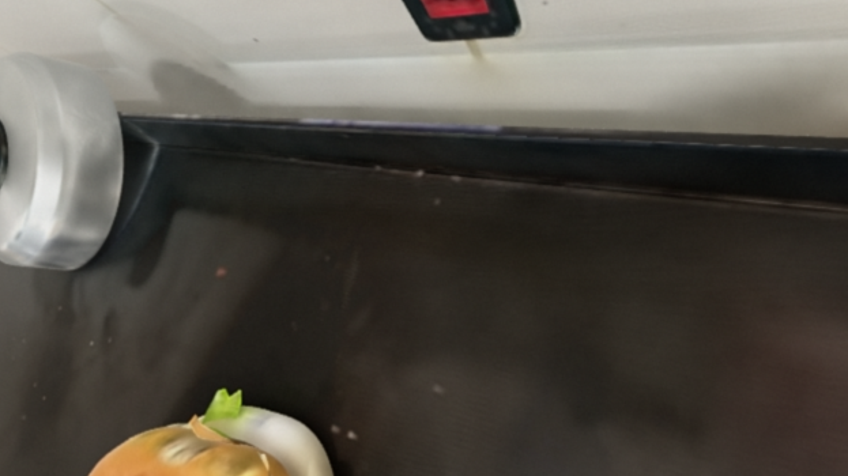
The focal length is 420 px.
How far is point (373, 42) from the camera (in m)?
0.335
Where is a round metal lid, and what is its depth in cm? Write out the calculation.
Location: (51, 176)
Opposite edges: (19, 264), (40, 54)
Size in the image = sqrt((40 - 19)**2 + (264 - 54)**2) = 211 px
Real size ~ 15.8 cm
Depth = focal length * real size / size in the image = 420 * 15.8 / 211 = 31.5 cm
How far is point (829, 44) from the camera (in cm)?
22.2
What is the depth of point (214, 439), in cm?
20.3
